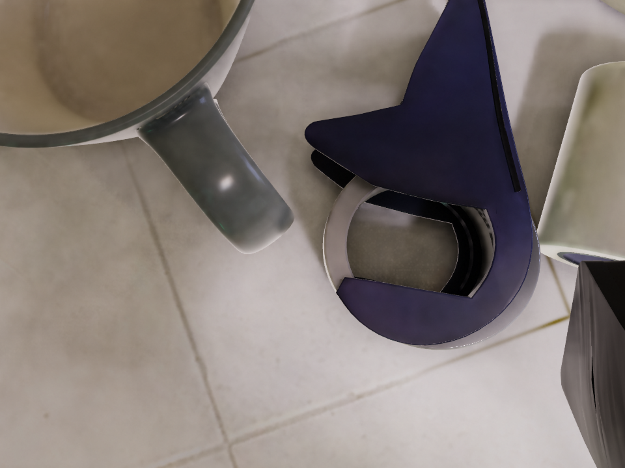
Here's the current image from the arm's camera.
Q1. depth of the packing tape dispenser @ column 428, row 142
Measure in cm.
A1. The estimated depth of the packing tape dispenser @ column 428, row 142 from the camera is 23.2 cm.

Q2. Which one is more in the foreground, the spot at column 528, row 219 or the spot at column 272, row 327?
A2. Comparing how far the spot at column 528, row 219 and the spot at column 272, row 327 are from the camera, the nearer is the spot at column 528, row 219.

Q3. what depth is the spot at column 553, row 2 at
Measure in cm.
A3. The distance between the camera and the spot at column 553, row 2 comes out to 29.0 cm.

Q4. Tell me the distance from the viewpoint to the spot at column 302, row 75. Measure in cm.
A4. The z-distance from the camera to the spot at column 302, row 75 is 29.1 cm.

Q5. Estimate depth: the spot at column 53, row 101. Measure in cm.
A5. From the lens, the spot at column 53, row 101 is about 27.6 cm away.

